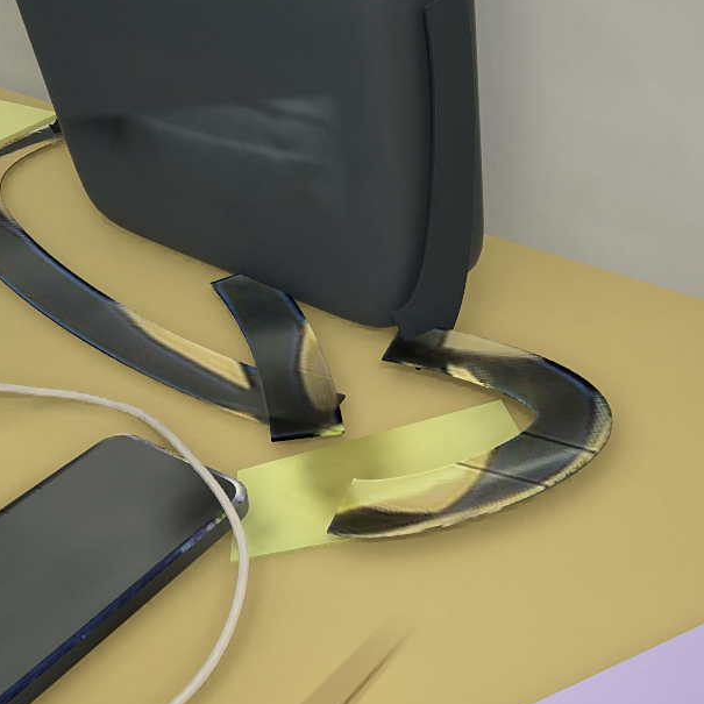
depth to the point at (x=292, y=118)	0.539 m
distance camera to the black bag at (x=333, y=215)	0.554 m
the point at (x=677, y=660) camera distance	0.414 m
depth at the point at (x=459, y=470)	0.485 m
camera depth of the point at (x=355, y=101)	0.512 m
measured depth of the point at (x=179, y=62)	0.570 m
